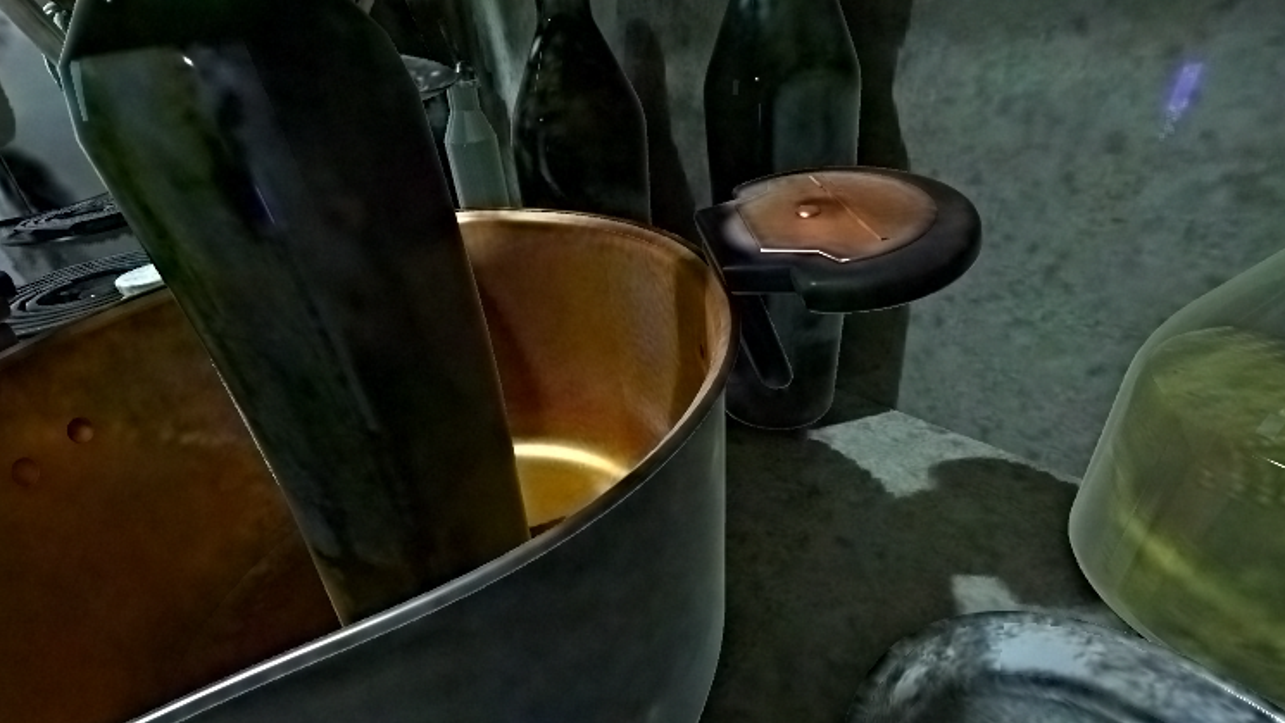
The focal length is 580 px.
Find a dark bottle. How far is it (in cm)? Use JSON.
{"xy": [582, 132], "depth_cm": 31.5}
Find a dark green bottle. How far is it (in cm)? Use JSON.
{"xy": [290, 209], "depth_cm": 11.8}
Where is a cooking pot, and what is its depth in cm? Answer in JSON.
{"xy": [14, 620], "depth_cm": 16.2}
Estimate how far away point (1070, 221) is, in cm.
22.9
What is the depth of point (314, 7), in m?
0.12
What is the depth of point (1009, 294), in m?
0.26
